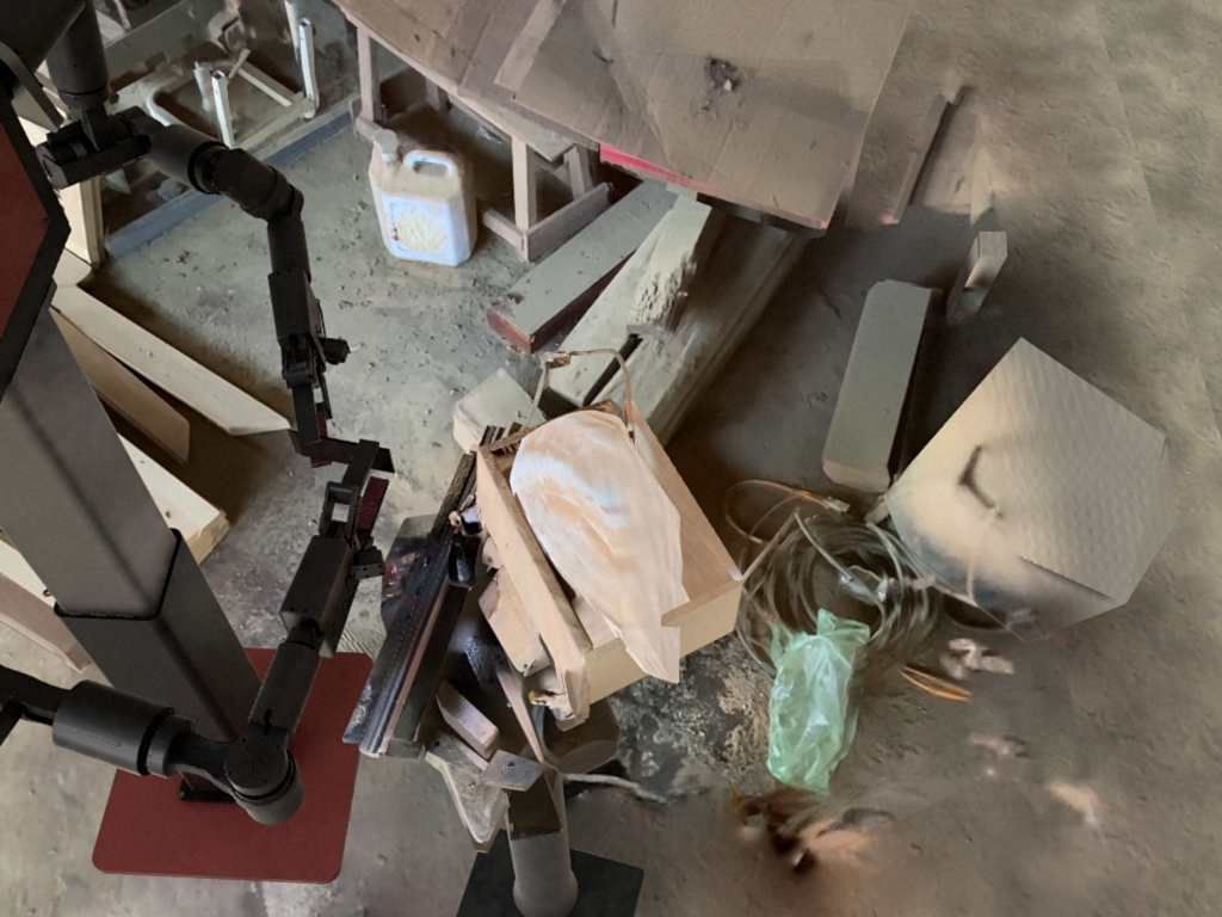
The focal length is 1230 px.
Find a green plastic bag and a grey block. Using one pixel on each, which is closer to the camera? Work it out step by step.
Green plastic bag: pixel (812, 708), depth: about 245.7 cm
Grey block: pixel (875, 413), depth: about 286.5 cm
Compare the depths: 245.7 < 286.5
Closer: green plastic bag
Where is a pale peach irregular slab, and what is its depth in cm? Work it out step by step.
Position in the image: (580, 512)
Edges: (552, 420), (678, 663)
Apparent size = sqrt((678 - 552)^2 + (663 - 420)^2) = 274 px
True size: about 27.3 cm
Depth = focal length * true size / apparent size = 1230 * 27.3 / 274 = 122.6 cm
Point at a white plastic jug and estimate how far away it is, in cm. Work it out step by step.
Position in the image: (432, 235)
Edges: (384, 205), (465, 205)
Apparent size = 465 - 384 = 81 px
True size: about 20.7 cm
Depth = focal length * true size / apparent size = 1230 * 20.7 / 81 = 314.3 cm
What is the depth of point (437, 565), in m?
1.495
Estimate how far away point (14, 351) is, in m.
1.340
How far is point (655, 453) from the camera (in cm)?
130.7
